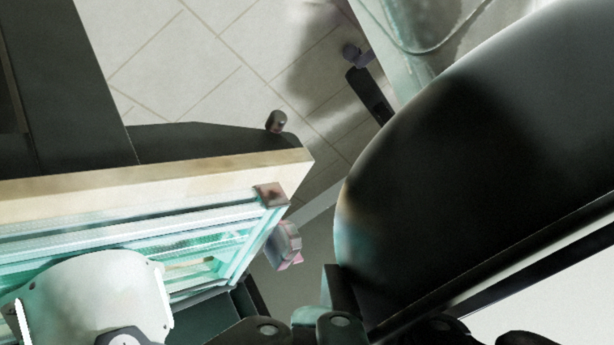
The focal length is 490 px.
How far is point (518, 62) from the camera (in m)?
0.11
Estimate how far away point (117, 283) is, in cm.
51.2
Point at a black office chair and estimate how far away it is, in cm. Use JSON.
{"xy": [366, 57], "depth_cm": 158.5}
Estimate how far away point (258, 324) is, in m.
0.12
